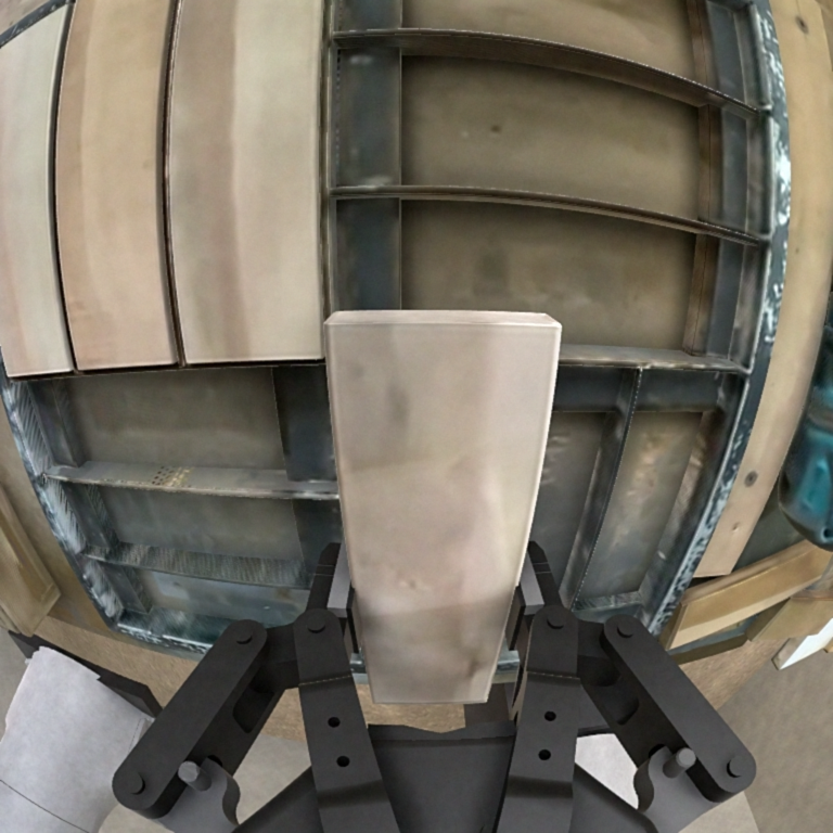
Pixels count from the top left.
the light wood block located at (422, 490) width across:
46 millimeters
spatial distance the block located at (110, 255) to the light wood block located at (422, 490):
118 millimeters
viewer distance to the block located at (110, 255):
99 millimeters
